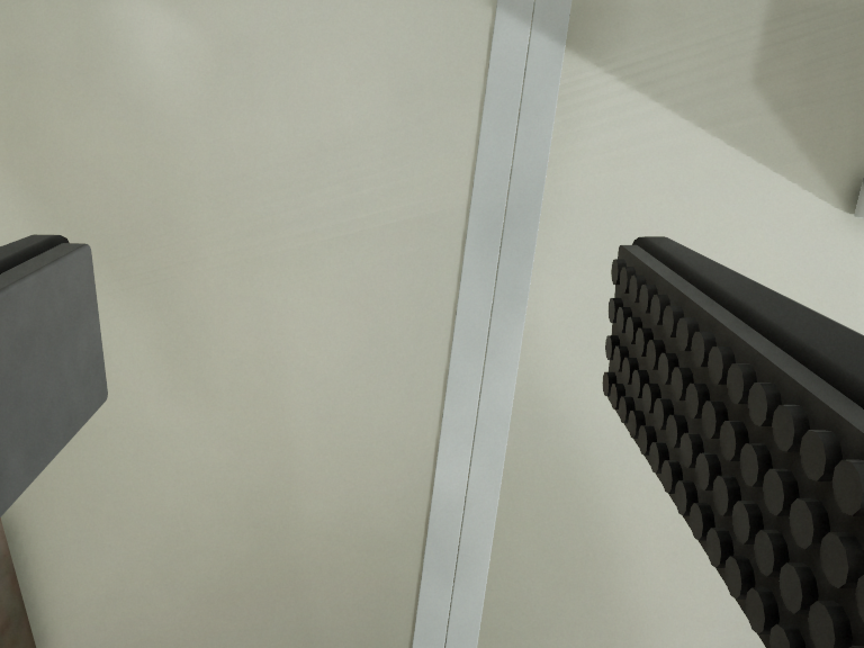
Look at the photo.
Q1. how far away is the surface at x=6, y=635 from the camera in this shot
Reply in plain English.
A1. Depth: 25.7 cm.

Q2. Forward distance along the tool axis, fingertips to the surface at x=19, y=646? Reply in plain English.
A2. Around 12.3 cm forward.

Q3. Vertical misalignment, gripper frame, to the surface at x=19, y=646: how much and which way? Reply in plain English.
A3. Shift 15.0 cm down to line up.

Q4. In the image from the wrist camera, what shift lines the gripper up on the surface at x=6, y=635? Reply in plain English.
A4. Slide 12.2 cm to the left and 14.2 cm down.

Q5. Quick one: lateral offset from the jaws to the surface at x=19, y=646? Reply in plain English.
A5. 12.1 cm to the left or so.

